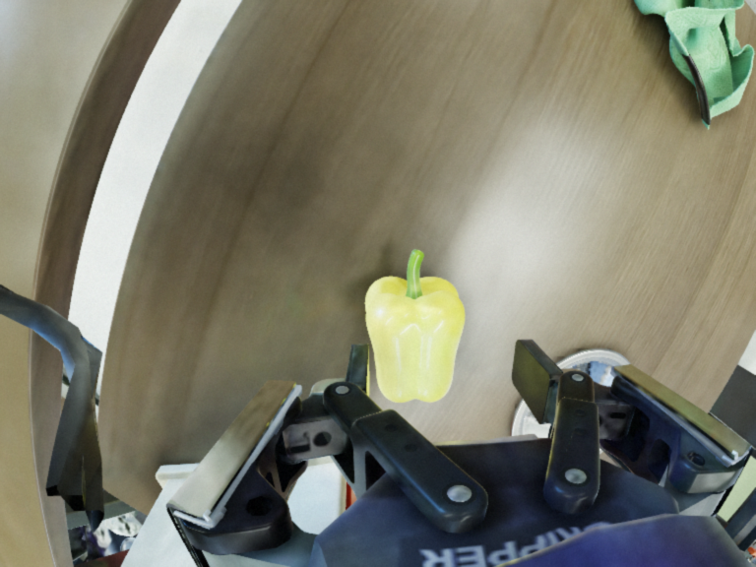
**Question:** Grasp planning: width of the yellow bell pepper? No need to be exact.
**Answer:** Roughly 0.04 m.

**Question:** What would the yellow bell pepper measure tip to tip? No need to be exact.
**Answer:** Roughly 0.07 m.

